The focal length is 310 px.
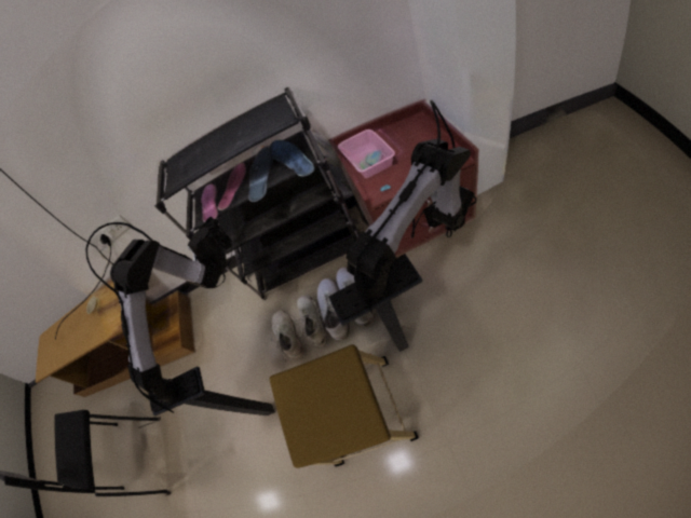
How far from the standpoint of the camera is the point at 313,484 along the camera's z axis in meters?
0.990

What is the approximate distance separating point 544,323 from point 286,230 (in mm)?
1176

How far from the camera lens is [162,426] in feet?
4.129

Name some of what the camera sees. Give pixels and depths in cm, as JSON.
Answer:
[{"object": "black shoe rack", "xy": [305, 209], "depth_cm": 115.5}, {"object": "black chair", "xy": [69, 453], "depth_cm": 79.8}, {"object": "brown stool", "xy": [323, 421], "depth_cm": 70.5}, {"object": "pink plastic basket", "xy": [351, 150], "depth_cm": 119.8}, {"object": "blue-grey insole", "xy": [258, 181], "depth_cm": 103.5}, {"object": "off-white shoe", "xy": [282, 321], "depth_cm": 131.0}]

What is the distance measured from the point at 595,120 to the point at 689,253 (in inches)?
41.67

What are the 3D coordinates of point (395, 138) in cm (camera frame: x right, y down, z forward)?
(20.3, -48.7, 118.7)

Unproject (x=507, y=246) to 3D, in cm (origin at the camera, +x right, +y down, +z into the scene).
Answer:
(72.2, -5.5, 125.7)

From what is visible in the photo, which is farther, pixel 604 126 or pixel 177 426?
pixel 604 126

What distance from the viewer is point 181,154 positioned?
0.969 m

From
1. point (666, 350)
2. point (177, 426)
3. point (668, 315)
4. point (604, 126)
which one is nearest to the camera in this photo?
point (666, 350)

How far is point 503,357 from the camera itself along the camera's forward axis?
3.426 feet

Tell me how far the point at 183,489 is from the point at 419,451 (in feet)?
3.715

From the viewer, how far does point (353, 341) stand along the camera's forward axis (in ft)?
4.101

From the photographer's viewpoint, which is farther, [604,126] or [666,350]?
[604,126]

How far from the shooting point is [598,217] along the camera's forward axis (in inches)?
46.21

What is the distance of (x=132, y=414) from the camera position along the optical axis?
4.374 feet

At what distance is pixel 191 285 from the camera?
159.8 cm

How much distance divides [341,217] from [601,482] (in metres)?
1.559
